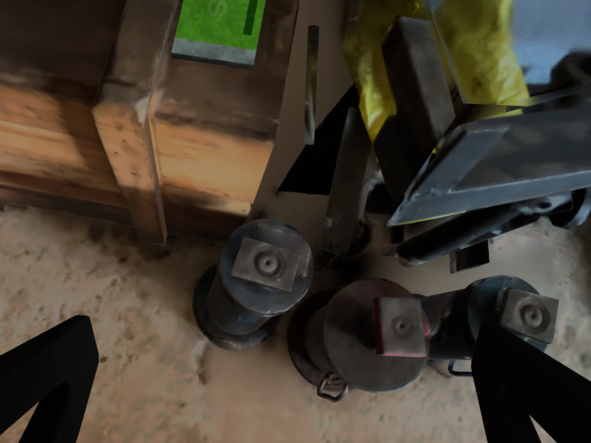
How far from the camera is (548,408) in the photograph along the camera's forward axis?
0.272ft

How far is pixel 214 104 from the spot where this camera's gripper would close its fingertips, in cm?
35.5

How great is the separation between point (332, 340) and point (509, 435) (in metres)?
0.454

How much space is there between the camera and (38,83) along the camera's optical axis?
410mm

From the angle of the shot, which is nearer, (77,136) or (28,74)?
(28,74)

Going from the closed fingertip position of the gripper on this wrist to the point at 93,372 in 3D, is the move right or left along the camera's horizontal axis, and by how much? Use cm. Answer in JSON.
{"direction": "left", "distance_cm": 4.5}

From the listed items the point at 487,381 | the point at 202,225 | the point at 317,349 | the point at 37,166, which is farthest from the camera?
the point at 202,225

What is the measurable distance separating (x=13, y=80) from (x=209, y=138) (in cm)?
16.6

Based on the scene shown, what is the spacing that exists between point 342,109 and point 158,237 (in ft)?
1.298

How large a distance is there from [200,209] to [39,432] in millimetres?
548

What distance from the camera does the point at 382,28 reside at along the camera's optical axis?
696 millimetres

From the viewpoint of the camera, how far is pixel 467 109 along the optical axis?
2.398ft

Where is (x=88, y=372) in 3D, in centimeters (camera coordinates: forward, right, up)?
(11.2, -4.7, -3.4)

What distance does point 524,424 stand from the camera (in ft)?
0.327

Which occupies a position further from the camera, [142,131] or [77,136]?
[77,136]

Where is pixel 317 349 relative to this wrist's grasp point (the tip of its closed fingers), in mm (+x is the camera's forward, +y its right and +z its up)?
(545, 32, -145)

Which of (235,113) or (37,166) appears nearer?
(235,113)

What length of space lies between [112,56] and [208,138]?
103 millimetres

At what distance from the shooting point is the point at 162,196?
61.5 cm

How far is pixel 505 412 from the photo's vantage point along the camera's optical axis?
101mm

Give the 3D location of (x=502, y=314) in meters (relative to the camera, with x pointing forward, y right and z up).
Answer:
(0.550, 0.232, -0.104)

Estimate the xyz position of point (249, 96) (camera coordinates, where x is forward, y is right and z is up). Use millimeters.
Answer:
(446, -42, 114)

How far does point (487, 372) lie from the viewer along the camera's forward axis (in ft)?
0.351

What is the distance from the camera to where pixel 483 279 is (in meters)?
0.624

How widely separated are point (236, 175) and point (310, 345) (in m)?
0.304

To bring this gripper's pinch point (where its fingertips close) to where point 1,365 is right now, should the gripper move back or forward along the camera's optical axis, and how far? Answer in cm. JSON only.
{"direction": "back", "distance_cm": 3.1}

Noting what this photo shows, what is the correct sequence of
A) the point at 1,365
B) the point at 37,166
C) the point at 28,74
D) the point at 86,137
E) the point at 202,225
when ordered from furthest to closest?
the point at 202,225 → the point at 37,166 → the point at 86,137 → the point at 28,74 → the point at 1,365
